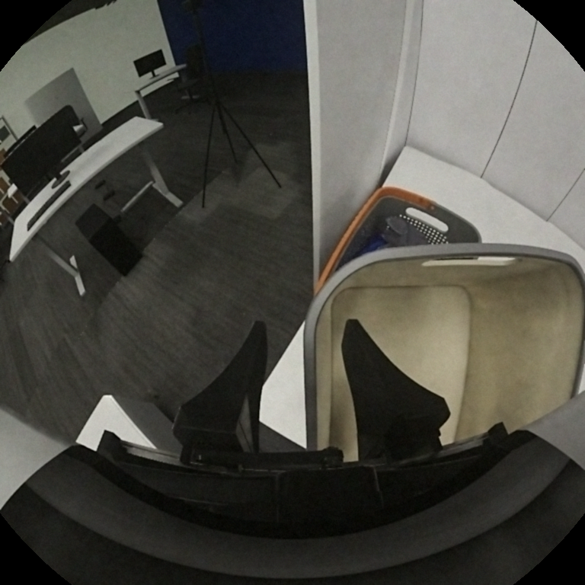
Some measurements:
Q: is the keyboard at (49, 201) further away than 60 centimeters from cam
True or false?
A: true
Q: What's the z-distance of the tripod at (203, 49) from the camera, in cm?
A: about 93.9 centimeters
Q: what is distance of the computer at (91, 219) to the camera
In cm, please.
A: about 131.8 centimeters
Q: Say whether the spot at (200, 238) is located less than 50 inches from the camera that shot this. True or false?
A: false
